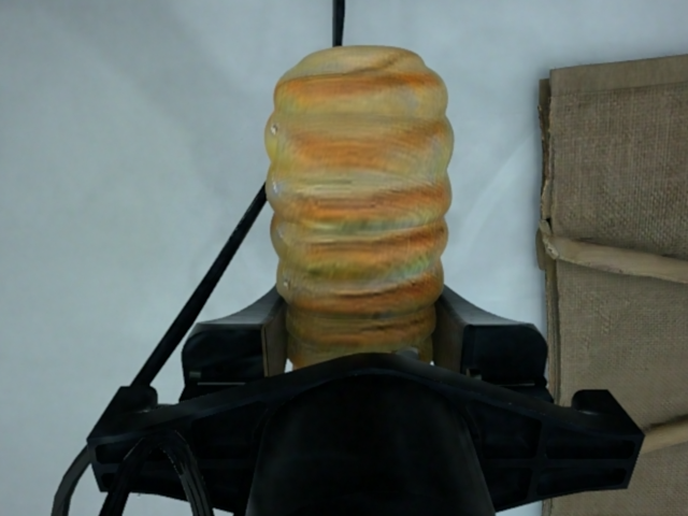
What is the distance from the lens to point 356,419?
0.349ft

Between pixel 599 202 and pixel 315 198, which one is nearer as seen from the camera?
pixel 315 198

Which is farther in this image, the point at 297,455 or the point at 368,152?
the point at 368,152

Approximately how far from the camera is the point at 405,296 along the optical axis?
0.176 meters

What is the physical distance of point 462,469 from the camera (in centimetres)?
10.2

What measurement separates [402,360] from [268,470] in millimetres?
41

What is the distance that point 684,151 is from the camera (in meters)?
0.294

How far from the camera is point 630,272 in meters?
0.308

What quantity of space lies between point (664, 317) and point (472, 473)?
0.997ft

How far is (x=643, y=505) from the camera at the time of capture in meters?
0.411

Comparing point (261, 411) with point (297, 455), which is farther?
point (261, 411)

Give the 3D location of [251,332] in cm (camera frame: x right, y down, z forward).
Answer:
(-2.6, 2.1, 14.0)

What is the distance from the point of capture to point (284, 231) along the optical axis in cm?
17.4

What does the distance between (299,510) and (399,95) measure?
118 mm

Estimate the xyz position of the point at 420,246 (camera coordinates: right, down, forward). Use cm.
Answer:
(2.7, -0.4, 17.1)

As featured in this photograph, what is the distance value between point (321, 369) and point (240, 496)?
40 millimetres

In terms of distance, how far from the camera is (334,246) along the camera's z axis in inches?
6.60
